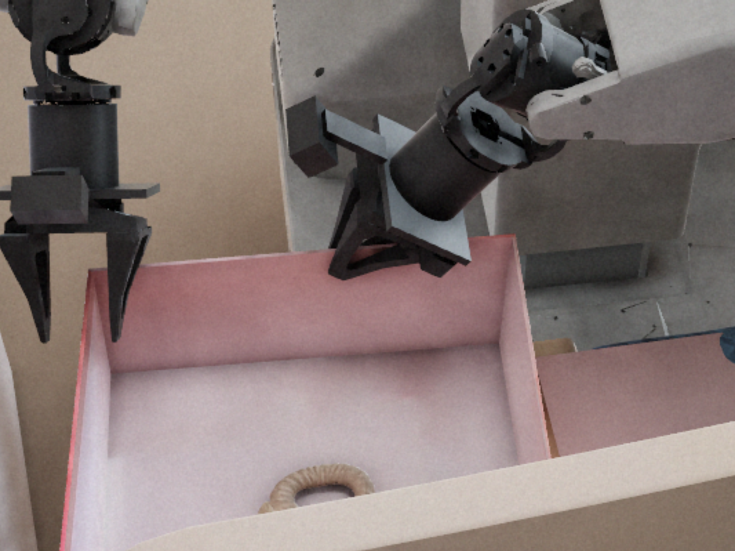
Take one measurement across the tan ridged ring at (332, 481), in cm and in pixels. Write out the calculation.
True size ≈ 6.8 cm
Opposite edges: (270, 493), (368, 475)
Apparent size = √((368 - 270)² + (493 - 475)²) = 100 px
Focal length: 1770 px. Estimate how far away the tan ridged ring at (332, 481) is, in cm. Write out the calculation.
Distance from the camera = focal length · true size / apparent size = 1770 · 6.8 / 100 = 120.4 cm
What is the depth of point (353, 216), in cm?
116.9
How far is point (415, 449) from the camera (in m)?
1.244
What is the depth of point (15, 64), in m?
2.116
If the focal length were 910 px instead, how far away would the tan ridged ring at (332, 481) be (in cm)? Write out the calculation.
Distance from the camera = focal length · true size / apparent size = 910 · 6.8 / 100 = 61.9 cm
